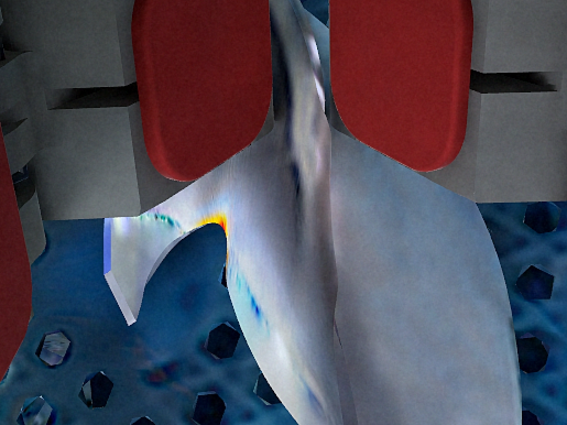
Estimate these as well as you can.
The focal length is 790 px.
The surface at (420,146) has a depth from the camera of 11.1cm.
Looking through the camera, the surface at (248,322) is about 13.3cm away.
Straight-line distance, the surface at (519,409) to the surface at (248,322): 5.2cm.
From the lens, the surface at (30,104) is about 9.9cm away.
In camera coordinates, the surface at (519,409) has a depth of 14.2cm.
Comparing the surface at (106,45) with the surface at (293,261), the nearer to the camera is the surface at (106,45).
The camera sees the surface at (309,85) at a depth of 13.4cm.
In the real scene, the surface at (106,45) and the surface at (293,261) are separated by 4.6cm, point to point.
